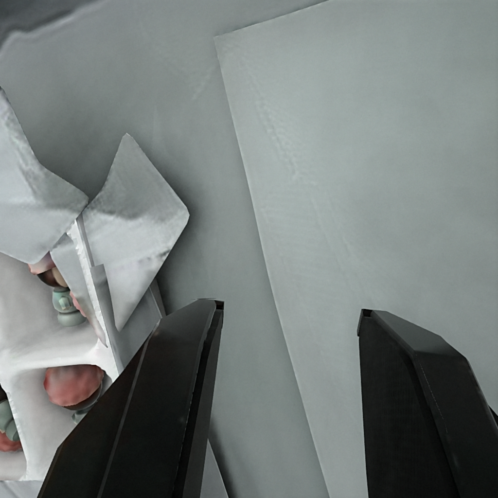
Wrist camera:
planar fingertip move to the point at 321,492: 1.1 centimetres right, 8.6 centimetres down.
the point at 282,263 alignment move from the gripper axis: 0.3 centimetres left, 2.0 centimetres down.
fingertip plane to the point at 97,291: 4.3 centimetres.
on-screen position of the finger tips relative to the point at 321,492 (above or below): Above.
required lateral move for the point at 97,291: Left.
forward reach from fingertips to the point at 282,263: 5.3 centimetres.
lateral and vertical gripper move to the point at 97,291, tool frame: 5.4 centimetres left, 2.5 centimetres down.
